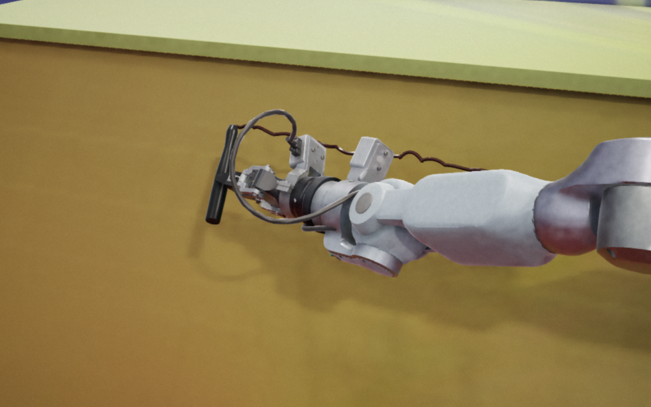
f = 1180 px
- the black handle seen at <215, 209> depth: 1.5 metres
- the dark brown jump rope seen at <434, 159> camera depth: 1.5 metres
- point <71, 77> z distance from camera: 1.9 metres
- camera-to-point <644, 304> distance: 1.6 metres
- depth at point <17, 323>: 2.1 metres
